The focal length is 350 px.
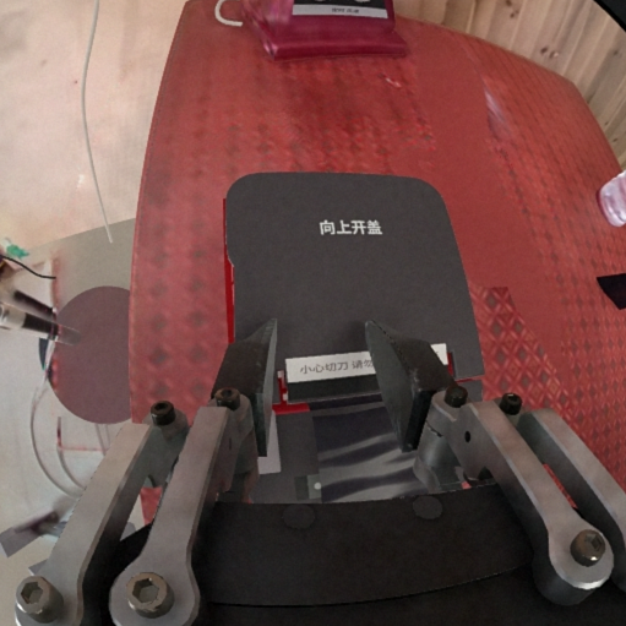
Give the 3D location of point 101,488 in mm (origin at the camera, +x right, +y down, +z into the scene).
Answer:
(-30, 24, 38)

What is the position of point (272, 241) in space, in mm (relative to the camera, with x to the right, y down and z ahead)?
(-17, -31, 147)

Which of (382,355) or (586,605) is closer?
(586,605)

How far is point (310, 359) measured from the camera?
136 millimetres

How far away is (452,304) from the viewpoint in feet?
0.504

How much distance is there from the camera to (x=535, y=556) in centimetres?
3.2

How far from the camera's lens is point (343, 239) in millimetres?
153

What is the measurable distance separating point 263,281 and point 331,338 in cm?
3.6

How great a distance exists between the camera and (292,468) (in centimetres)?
12.7

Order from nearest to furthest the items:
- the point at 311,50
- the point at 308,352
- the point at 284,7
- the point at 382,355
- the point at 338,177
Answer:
1. the point at 382,355
2. the point at 308,352
3. the point at 338,177
4. the point at 284,7
5. the point at 311,50

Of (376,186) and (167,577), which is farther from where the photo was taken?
(376,186)

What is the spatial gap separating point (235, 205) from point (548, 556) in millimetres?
157

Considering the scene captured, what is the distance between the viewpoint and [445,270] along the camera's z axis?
158 mm

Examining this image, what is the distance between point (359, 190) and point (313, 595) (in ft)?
0.533

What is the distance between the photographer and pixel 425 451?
7.4cm

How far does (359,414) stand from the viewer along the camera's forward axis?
0.136 meters

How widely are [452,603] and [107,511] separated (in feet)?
0.150

